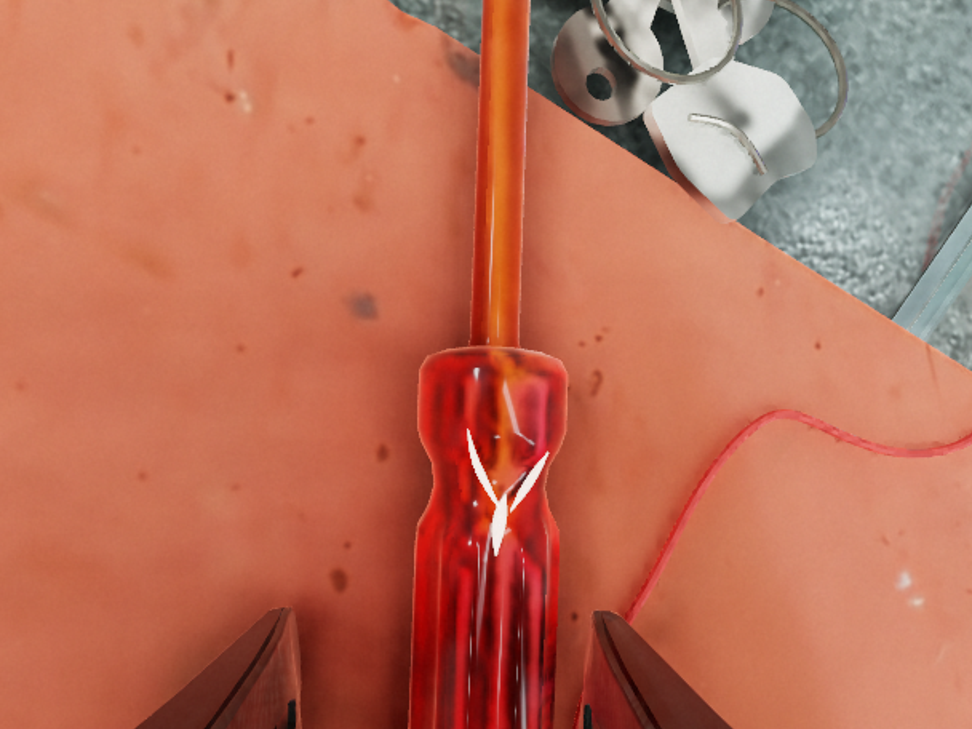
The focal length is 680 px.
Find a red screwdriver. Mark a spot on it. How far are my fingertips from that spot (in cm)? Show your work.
Where the fingertips would meet: at (437, 649), depth: about 9.7 cm
Red screwdriver: at (504, 592), depth: about 8.9 cm
Forward = object depth - fingertip depth = 8.9 - 9.7 = -0.8 cm
Right of the fingertips: about 0.9 cm
Down from the fingertips: about -1.1 cm
Straight-line distance = sqrt(forward^2 + right^2 + down^2) = sqrt((-0.8)^2 + 0.9^2 + (-1.1)^2) = 1.6 cm
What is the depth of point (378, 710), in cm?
10.5
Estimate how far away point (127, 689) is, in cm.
9.8
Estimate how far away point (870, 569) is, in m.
0.122
